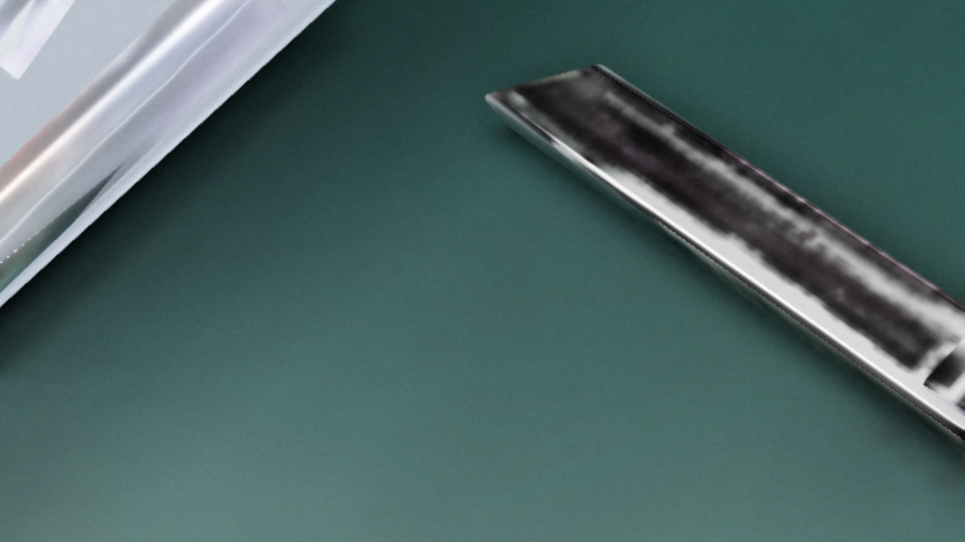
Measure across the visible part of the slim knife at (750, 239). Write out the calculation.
Actual size ≈ 1.2 cm
Endpoints: (721, 280), (788, 187)
Size in pixels = sqrt((788 - 721)^2 + (280 - 187)^2) = 115 px
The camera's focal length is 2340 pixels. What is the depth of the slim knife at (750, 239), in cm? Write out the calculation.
Depth = focal length * actual size / size in pixels = 2340 * 1.2 / 115 = 24.4 cm
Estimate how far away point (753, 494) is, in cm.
22.6
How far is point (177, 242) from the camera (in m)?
0.285
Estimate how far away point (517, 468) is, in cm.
24.2
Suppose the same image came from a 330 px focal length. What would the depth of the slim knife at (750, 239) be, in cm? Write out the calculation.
Depth = focal length * actual size / size in pixels = 330 * 1.2 / 115 = 3.4 cm
